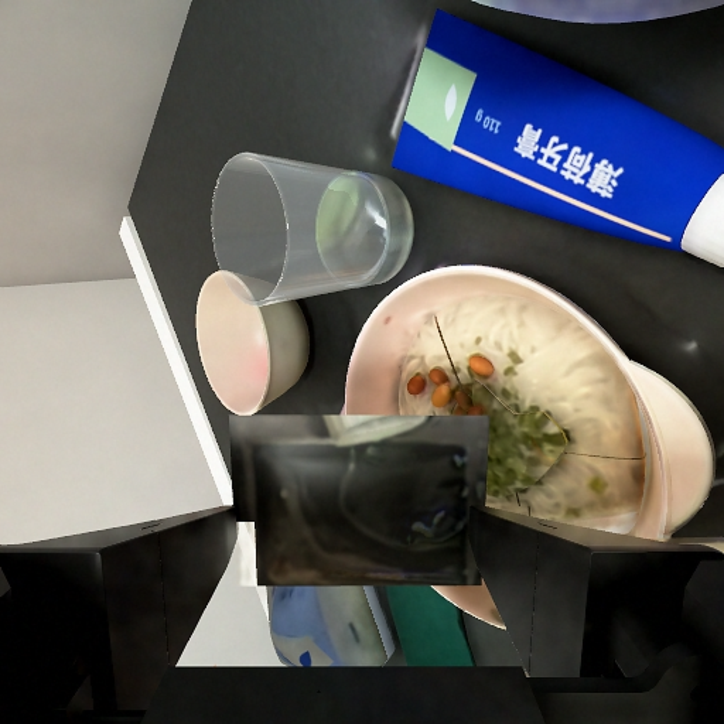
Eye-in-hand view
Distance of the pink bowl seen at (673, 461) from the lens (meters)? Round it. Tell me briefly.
Its depth is about 0.16 m.
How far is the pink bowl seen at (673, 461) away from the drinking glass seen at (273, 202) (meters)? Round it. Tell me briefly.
Roughly 0.23 m in a straight line.
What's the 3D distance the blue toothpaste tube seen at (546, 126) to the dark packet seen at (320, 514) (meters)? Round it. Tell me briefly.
roughly 0.17 m
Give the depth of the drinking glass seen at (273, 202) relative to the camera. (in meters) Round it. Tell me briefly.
It's about 0.29 m away.
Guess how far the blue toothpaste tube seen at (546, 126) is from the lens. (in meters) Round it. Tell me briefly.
0.20 m.
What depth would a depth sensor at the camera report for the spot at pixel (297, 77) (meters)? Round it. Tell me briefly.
0.34 m, roughly.
